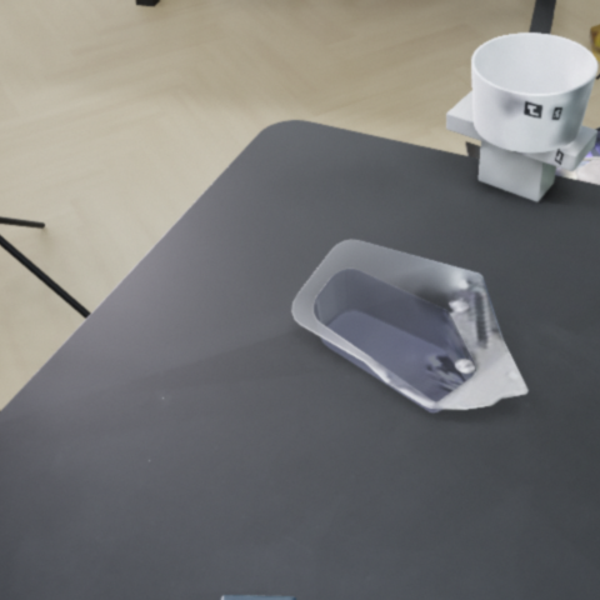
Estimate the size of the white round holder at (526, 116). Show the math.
Actual size ≈ 11.4 cm
Opposite edges: (472, 92), (590, 92)
Apparent size = 590 - 472 = 118 px
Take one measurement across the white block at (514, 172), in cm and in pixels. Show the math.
Actual size ≈ 8.2 cm
Opposite edges: (480, 161), (551, 185)
Apparent size = √((551 - 480)² + (185 - 161)²) = 75 px
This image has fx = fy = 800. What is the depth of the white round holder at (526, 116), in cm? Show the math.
Distance from the camera = focal length · actual size / apparent size = 800 · 11.4 / 118 = 77.3 cm
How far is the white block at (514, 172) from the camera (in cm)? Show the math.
Distance from the camera = focal length · actual size / apparent size = 800 · 8.2 / 75 = 87.5 cm
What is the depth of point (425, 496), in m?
0.613
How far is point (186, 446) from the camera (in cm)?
64.6
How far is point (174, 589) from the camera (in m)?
0.561
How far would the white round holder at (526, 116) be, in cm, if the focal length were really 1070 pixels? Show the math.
Distance from the camera = focal length · actual size / apparent size = 1070 · 11.4 / 118 = 103.4 cm
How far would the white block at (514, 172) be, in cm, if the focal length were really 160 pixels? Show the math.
Distance from the camera = focal length · actual size / apparent size = 160 · 8.2 / 75 = 17.5 cm
